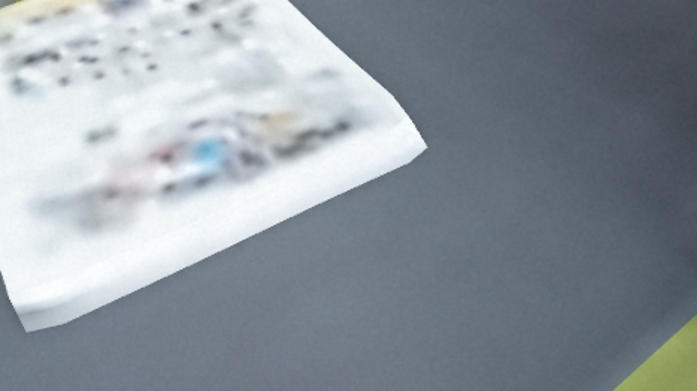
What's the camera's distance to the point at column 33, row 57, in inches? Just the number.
14.9
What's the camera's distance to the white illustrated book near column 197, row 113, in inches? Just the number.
13.1
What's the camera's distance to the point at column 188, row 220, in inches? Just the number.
10.9
